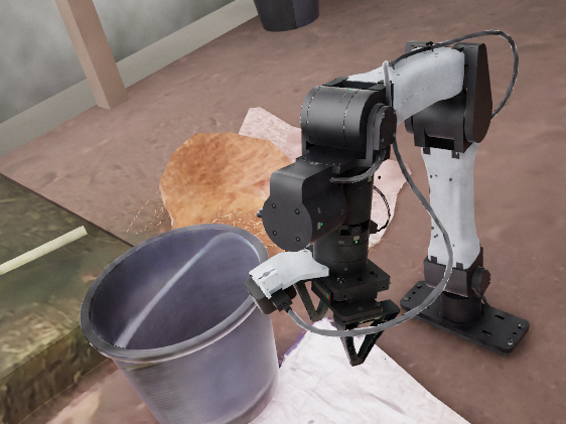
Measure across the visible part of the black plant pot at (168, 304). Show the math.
True size ≈ 32.2 cm
Edge pixels: (134, 245), (270, 401)
Size in the image = √((270 − 134)² + (401 − 245)²) = 207 px
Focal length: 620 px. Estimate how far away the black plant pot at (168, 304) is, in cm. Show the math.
Distance from the camera = focal length × true size / size in the image = 620 × 32.2 / 207 = 96.4 cm
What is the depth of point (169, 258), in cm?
101.4
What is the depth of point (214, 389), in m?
0.87
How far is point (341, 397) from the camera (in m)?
0.96
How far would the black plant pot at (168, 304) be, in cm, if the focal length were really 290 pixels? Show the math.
Distance from the camera = focal length × true size / size in the image = 290 × 32.2 / 207 = 45.1 cm
